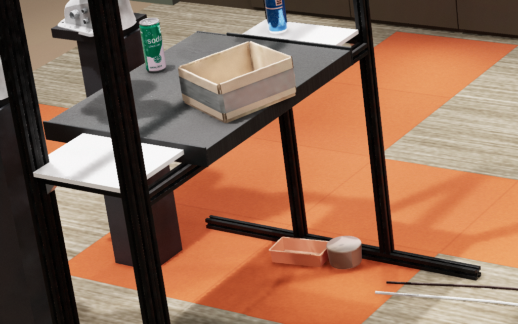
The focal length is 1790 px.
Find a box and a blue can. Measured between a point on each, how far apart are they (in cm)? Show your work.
Box: pixel (217, 91), depth ≈ 419.1 cm
Blue can: pixel (279, 22), depth ≈ 473.3 cm
Offset across the image ≈ 25.4 cm
Depth offset = 473.3 − 419.1 = 54.2 cm
Total distance = √(offset across the image² + depth offset²) = √(25.4² + 54.2²) = 59.9 cm
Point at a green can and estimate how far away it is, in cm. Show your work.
Pixel: (156, 50)
Edges: (148, 18), (156, 73)
Span in pixels = √((156 − 148)² + (73 − 18)²) = 56 px
Actual span ≈ 14.2 cm
Depth = focal length × actual span ÷ span in pixels = 1790 × 14.2 ÷ 56 = 453.9 cm
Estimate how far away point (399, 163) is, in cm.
557.5
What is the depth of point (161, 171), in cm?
507.1
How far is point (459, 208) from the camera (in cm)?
523.4
